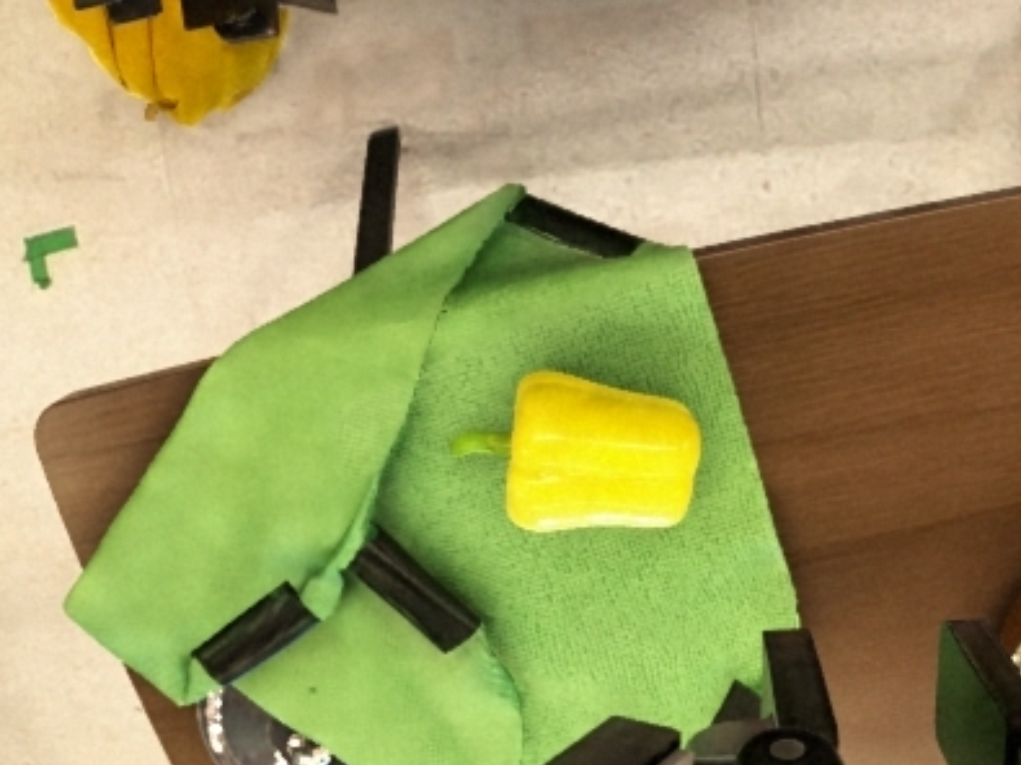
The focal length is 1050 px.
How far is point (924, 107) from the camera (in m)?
0.990
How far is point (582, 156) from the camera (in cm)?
100.2
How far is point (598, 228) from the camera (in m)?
0.367
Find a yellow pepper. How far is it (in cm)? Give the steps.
Location: (650, 453)
Edge pixels: (450, 452), (699, 452)
Apparent size = 699 - 450 = 249 px
True size ~ 7.6 cm
Depth = focal length * true size / apparent size = 1050 * 7.6 / 249 = 32.0 cm
